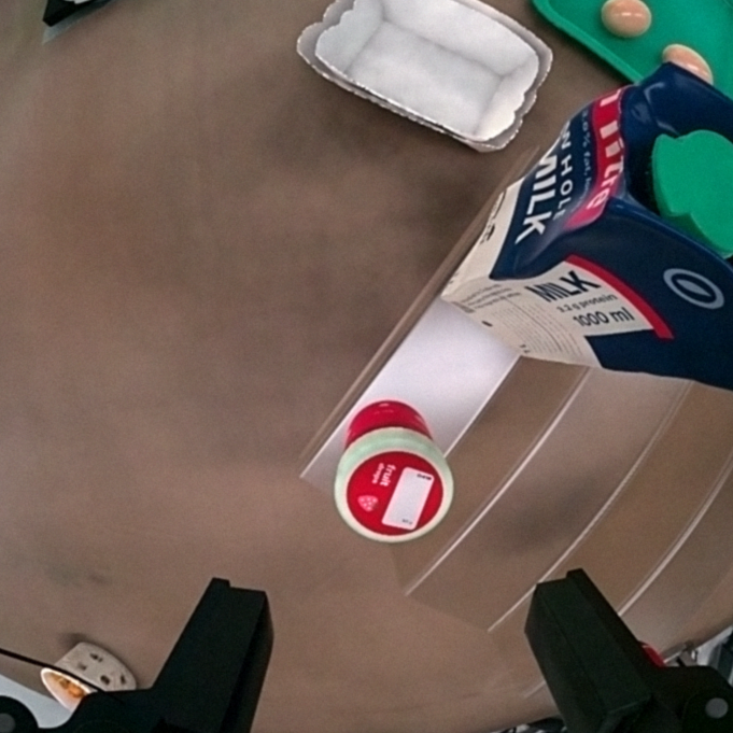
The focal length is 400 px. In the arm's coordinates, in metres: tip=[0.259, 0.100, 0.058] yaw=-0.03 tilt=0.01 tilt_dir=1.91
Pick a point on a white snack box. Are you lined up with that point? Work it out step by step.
White snack box: pixel (455, 46)
Where the gripper would land: (391, 485)
Error right in the image ~ 0.057 m
Error up in the image ~ 0.292 m
Image right, in the arm's axes = (cos(yaw), sin(yaw)) = (cos(-0.03), sin(-0.03)) = (1.000, -0.030)
Image up, in the arm's axes = (-sin(yaw), cos(yaw)) = (0.030, 1.000)
Move = error right * image right + error up * image up = 0.057 * (1.000, -0.030) + 0.292 * (0.030, 1.000) = (0.066, 0.290) m
Goal = tip + move = (0.259, 0.100) + (0.066, 0.290) = (0.325, 0.390) m
Length of the move = sqrt(0.066**2 + 0.290**2) = 0.297 m
Lined up (within 0.02 m)? 0.297 >= 0.02, so no
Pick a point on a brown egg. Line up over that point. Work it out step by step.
Brown egg: pixel (624, 9)
Where the gripper would land: (391, 485)
Error right in the image ~ 0.212 m
Error up in the image ~ 0.347 m
Image right, in the arm's axes = (cos(yaw), sin(yaw)) = (cos(-0.03), sin(-0.03)) = (1.000, -0.030)
Image up, in the arm's axes = (-sin(yaw), cos(yaw)) = (0.030, 1.000)
Move = error right * image right + error up * image up = 0.212 * (1.000, -0.030) + 0.347 * (0.030, 1.000) = (0.222, 0.341) m
Goal = tip + move = (0.259, 0.100) + (0.222, 0.341) = (0.481, 0.441) m
Length of the move = sqrt(0.222**2 + 0.341**2) = 0.407 m
Lined up before the move (within 0.02 m)? 0.407 >= 0.02, so no
